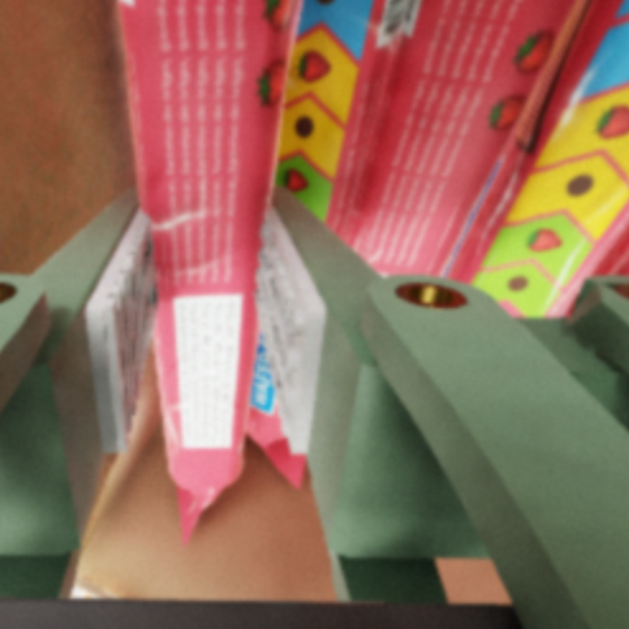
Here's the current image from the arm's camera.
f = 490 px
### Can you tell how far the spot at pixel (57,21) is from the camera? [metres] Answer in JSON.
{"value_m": 0.090}

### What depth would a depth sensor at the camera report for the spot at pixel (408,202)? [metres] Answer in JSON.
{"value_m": 0.122}

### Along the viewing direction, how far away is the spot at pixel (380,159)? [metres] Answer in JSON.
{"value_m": 0.119}

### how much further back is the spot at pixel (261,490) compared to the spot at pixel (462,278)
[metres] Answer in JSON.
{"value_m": 0.069}

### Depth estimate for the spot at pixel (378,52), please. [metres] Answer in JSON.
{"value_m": 0.106}

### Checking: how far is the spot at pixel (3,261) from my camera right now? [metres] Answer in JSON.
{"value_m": 0.091}

